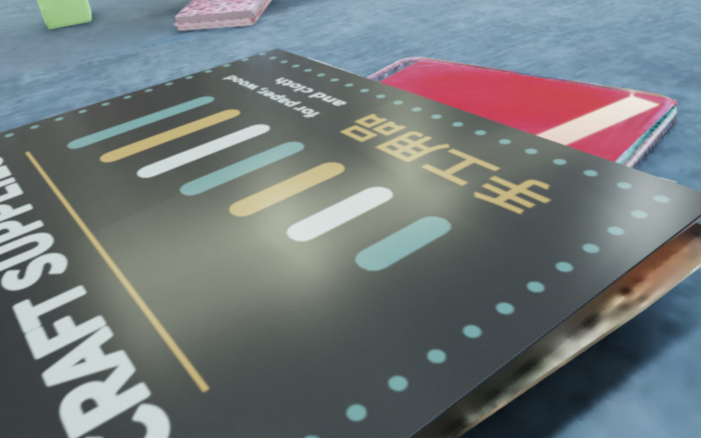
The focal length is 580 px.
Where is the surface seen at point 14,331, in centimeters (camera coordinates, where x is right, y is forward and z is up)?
(-7.0, 11.9, -2.4)

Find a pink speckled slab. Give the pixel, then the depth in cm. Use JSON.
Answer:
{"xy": [223, 23], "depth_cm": 41.7}

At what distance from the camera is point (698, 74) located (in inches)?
10.86

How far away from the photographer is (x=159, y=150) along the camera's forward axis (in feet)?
0.61

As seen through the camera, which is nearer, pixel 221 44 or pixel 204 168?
pixel 204 168

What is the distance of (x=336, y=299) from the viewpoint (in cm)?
11.9

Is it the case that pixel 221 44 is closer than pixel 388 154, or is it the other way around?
pixel 388 154

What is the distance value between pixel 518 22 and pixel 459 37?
43 millimetres

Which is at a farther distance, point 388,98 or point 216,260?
point 388,98

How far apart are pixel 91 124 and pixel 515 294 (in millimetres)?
166

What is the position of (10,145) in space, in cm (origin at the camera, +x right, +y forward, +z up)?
(-12.1, 20.0, 2.6)

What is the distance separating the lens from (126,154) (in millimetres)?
185

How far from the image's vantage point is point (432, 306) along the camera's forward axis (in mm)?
116

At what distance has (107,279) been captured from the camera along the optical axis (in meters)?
0.13

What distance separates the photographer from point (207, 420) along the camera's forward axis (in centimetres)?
9.7

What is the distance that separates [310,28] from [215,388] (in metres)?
0.34

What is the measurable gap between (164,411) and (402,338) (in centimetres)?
4.4

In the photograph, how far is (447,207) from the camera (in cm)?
14.4
